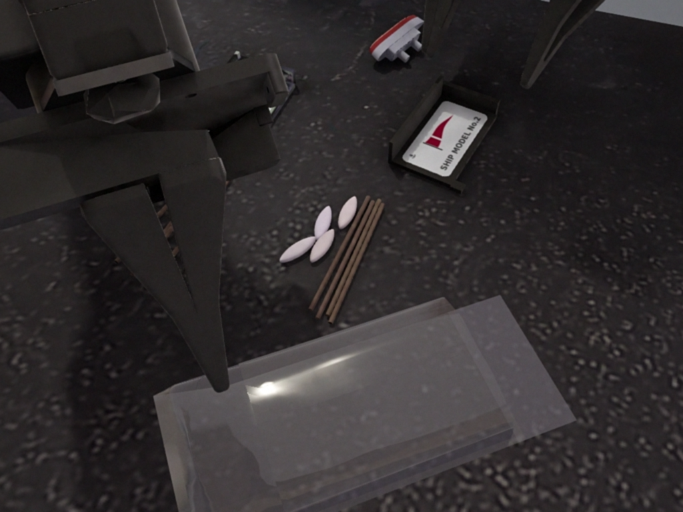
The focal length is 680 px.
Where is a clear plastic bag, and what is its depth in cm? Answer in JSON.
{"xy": [242, 457], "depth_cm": 23.4}
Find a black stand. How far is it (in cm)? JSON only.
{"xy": [445, 145], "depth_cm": 35.1}
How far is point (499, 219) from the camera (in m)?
0.33
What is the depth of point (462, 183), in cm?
34.0
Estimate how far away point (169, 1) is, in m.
0.23
